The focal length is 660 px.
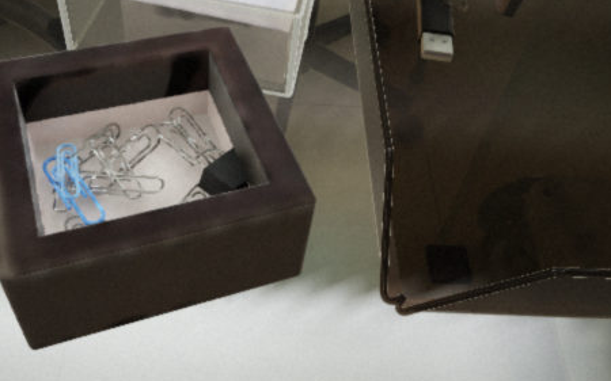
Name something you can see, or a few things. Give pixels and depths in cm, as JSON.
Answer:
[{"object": "black usb stick", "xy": [432, 30], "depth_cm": 27.1}, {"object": "small black binder clip", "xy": [227, 176], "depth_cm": 19.3}]

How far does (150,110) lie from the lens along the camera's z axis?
221mm

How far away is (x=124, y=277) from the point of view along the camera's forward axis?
0.169 meters

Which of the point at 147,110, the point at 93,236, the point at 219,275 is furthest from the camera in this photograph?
the point at 147,110

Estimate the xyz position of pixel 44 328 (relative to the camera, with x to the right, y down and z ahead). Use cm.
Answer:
(-6.9, 3.6, 17.3)

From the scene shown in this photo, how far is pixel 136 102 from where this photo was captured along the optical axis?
0.709 ft

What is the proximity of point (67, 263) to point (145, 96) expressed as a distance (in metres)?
0.077

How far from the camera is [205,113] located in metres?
0.232

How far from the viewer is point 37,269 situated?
0.154 meters

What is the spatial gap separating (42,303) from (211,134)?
8.5 centimetres

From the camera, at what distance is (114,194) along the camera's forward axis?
199 mm

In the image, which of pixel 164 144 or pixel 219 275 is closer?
pixel 219 275

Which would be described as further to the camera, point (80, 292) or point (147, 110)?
point (147, 110)

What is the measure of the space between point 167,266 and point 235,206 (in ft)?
0.078

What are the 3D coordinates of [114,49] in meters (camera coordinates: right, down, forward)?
(-0.060, -0.045, 0.204)

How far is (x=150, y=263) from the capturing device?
6.63 inches

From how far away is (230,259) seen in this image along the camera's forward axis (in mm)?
182

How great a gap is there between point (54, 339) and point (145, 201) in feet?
0.161
